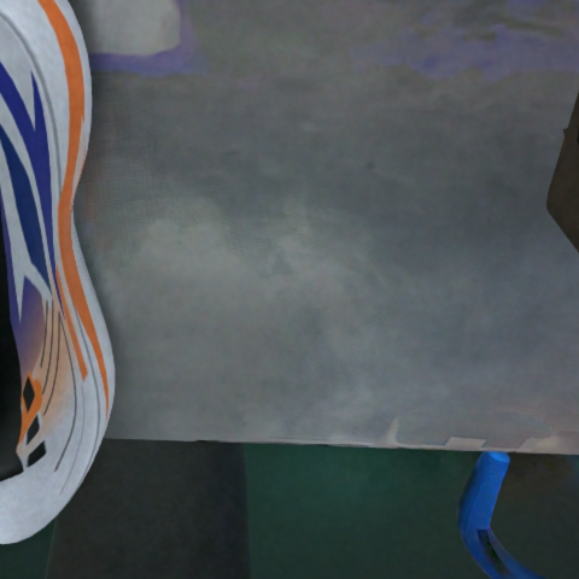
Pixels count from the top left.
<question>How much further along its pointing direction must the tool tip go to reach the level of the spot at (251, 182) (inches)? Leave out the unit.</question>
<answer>7.6</answer>
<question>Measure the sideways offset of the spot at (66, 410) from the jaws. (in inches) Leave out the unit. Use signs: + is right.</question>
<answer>-1.9</answer>
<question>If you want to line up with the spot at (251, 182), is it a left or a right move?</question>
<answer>right</answer>
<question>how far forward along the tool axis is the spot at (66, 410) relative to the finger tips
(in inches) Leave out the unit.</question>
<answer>5.4</answer>
